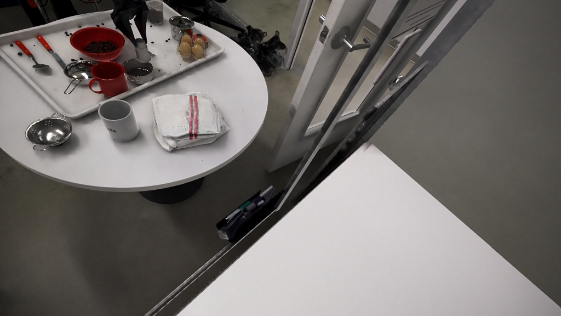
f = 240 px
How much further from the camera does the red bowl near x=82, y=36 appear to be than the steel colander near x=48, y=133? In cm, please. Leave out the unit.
19.0

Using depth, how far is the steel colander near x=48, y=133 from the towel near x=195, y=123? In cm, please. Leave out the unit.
40.1

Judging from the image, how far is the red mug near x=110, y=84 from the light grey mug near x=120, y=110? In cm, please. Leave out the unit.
10.8

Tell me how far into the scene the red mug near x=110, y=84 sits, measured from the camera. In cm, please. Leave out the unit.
77.1

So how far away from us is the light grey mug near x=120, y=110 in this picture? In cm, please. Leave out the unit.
73.8

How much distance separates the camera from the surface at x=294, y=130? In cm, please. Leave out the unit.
134.1

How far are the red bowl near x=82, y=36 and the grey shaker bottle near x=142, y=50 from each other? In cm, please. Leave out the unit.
27.2

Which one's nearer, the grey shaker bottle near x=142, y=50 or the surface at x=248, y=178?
grey shaker bottle near x=142, y=50

